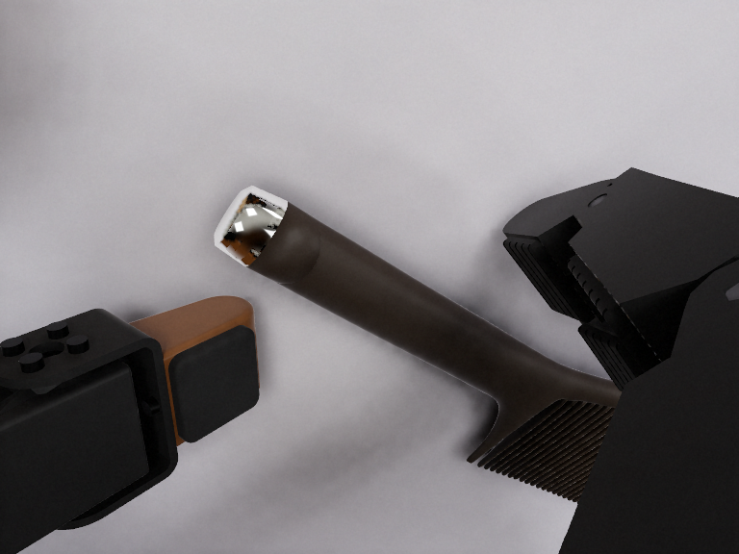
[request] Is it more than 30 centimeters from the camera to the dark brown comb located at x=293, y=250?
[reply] No.
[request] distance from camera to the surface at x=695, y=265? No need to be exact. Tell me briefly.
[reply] About 7 centimeters.
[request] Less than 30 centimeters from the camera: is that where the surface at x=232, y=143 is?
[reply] Yes.
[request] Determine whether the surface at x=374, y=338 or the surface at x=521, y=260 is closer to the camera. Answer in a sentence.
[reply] I'd say the surface at x=521, y=260.
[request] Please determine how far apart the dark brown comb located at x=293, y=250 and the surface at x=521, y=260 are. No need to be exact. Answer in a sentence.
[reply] It's about 5 centimeters.
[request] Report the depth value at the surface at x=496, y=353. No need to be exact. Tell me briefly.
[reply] 16 centimeters or so.
